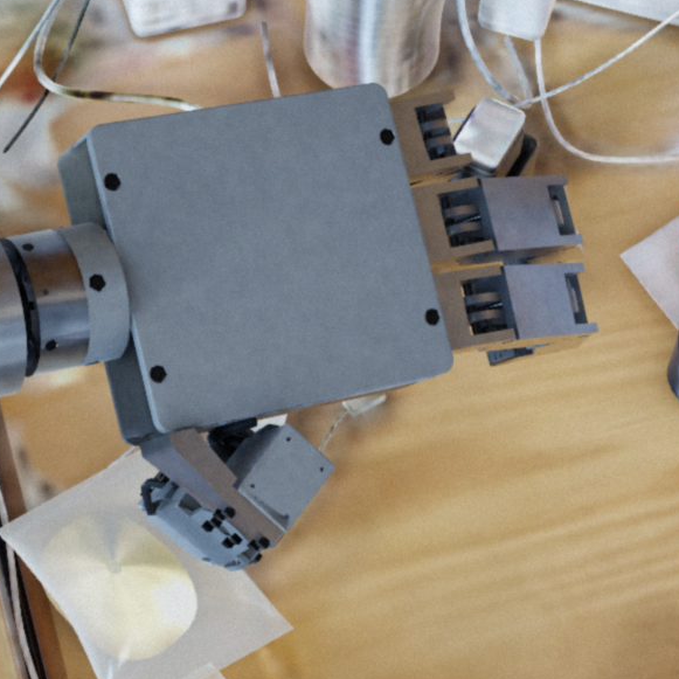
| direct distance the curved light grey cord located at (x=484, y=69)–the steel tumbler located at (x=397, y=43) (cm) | 4.7 |
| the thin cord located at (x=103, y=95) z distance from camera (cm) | 97.3 |
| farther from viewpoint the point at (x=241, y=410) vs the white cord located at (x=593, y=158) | white cord located at (x=593, y=158) |
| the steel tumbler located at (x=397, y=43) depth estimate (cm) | 100.0 |
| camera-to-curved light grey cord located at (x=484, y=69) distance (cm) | 97.7 |
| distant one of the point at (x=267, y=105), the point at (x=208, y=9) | point at (x=208, y=9) |
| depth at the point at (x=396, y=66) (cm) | 101.5 |
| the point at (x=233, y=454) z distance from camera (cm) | 68.5 |
